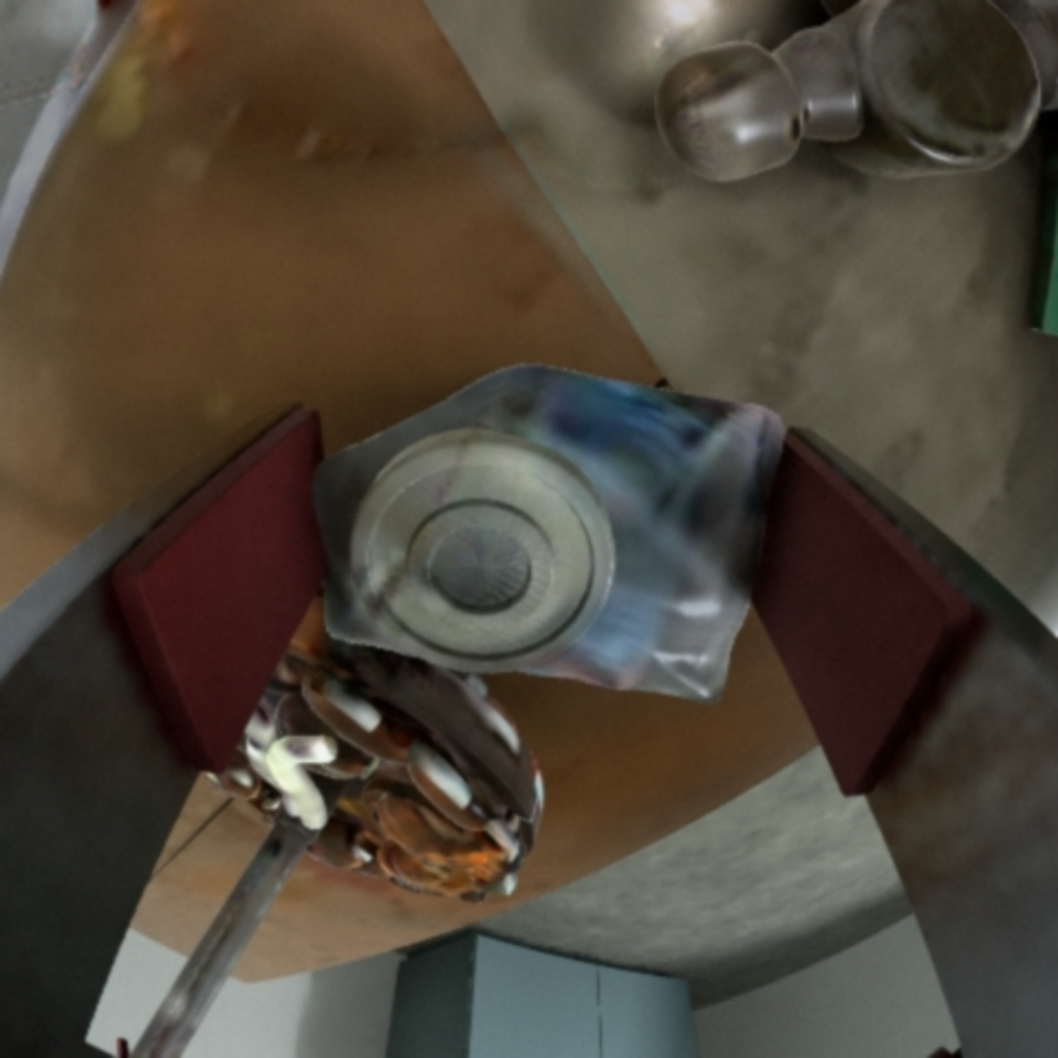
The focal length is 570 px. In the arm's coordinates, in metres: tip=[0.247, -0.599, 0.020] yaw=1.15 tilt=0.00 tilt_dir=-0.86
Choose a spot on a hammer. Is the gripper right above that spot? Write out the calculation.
Hammer: pixel (865, 76)
Going straight down, the gripper lands at: (541, 376)
Gap right in the picture ≈ 0.059 m
Gap up in the picture ≈ 0.079 m
Picture right, in the arm's axes = (cos(yaw), sin(yaw)) = (cos(1.15), sin(1.15)) = (0.408, 0.913)
Picture up, in the arm's axes = (-sin(yaw), cos(yaw)) = (-0.913, 0.408)
Move = gap right × picture right + gap up × picture up = 0.059 × (0.408, 0.913) + 0.079 × (-0.913, 0.408) = (-0.048, 0.086) m
Target = tip + move = (0.247, -0.599) + (-0.048, 0.086) = (0.199, -0.513) m
Distance to move = √((-0.048)² + 0.086²) = 0.098 m
Lined up (within 0.02 m)? 0.098 ≥ 0.02, so no
